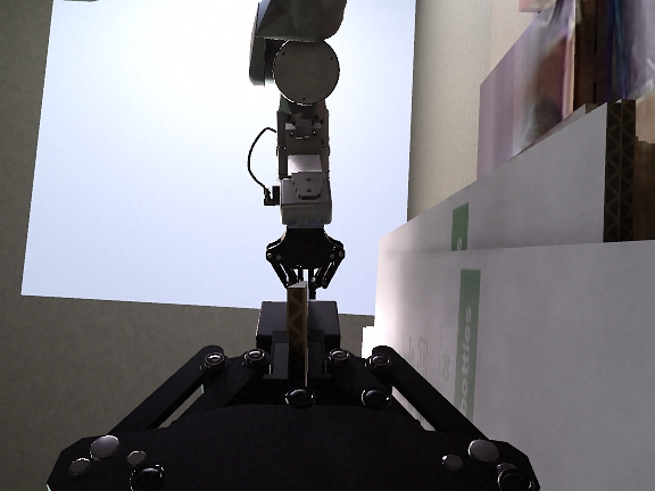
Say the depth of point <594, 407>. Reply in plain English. Seen from the camera, point <594, 407> lies at a depth of 16.1 centimeters.
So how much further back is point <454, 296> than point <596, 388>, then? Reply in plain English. The range offset of point <454, 296> beyond point <596, 388> is 16.0 centimeters.
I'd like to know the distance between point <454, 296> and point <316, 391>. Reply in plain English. The distance separating point <454, 296> and point <316, 391> is roughly 19.4 centimeters.
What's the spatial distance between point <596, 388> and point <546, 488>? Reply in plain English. Measured in 3D, the distance from point <596, 388> to point <546, 488> is 4.7 centimeters.
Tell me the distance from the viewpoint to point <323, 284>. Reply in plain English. The distance from the camera to point <323, 284> is 68.5 centimeters.
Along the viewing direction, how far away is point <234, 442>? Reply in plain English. By my estimate, point <234, 442> is 11.6 centimeters from the camera.
